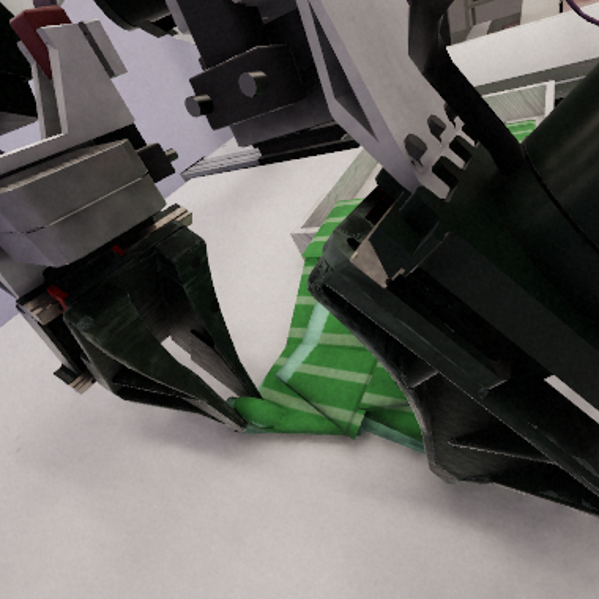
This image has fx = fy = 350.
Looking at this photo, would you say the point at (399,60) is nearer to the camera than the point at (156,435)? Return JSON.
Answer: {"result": true}
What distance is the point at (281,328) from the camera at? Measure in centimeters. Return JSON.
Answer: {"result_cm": 30.9}
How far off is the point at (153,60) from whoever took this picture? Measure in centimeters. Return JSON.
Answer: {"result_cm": 80.4}
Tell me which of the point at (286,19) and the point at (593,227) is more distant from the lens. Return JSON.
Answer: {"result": "point at (286,19)"}
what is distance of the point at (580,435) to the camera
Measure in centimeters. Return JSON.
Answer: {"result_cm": 7.7}
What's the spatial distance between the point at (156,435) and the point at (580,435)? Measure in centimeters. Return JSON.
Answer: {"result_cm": 27.3}
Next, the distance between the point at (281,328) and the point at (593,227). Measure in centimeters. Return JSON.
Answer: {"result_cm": 26.5}
